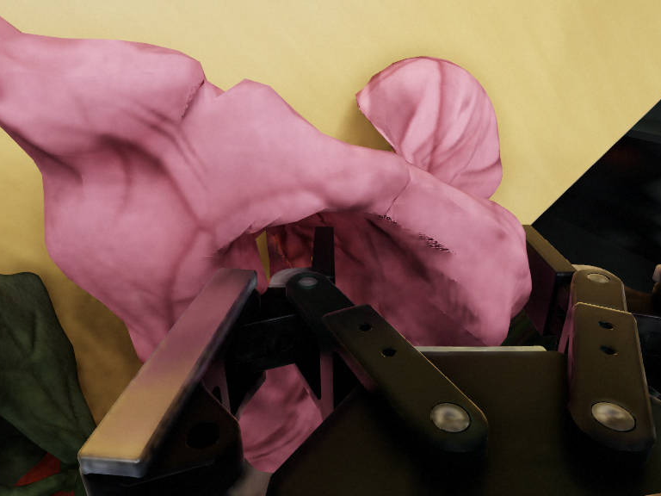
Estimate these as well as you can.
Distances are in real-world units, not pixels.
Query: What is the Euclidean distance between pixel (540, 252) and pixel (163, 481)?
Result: 11.7cm
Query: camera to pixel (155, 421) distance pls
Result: 7.3cm
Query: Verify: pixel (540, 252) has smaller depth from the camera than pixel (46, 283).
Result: Yep
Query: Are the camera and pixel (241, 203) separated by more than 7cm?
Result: Yep
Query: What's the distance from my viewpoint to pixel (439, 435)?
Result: 6.8cm
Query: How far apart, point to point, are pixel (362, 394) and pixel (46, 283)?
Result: 19.4cm
